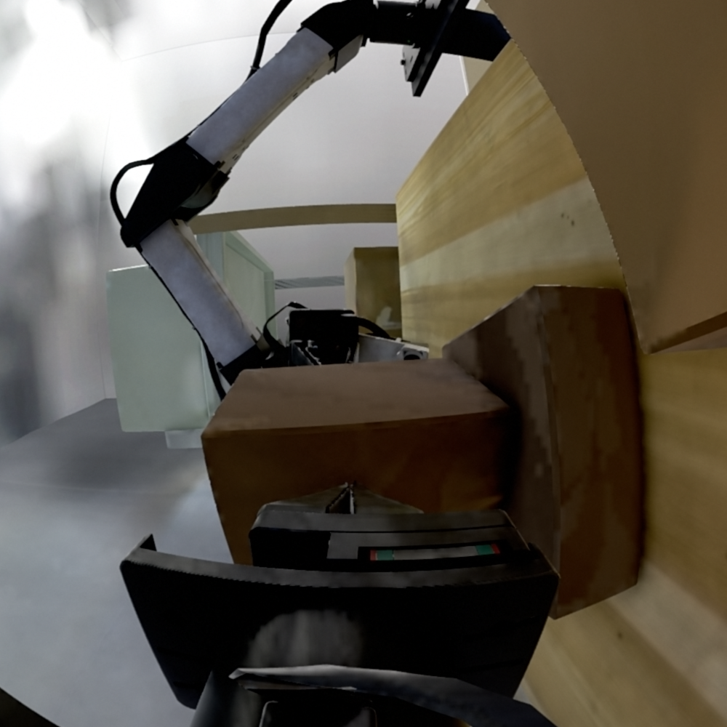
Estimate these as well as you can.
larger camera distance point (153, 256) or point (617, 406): point (153, 256)
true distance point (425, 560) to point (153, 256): 42.9 cm
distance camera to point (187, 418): 73.1 cm
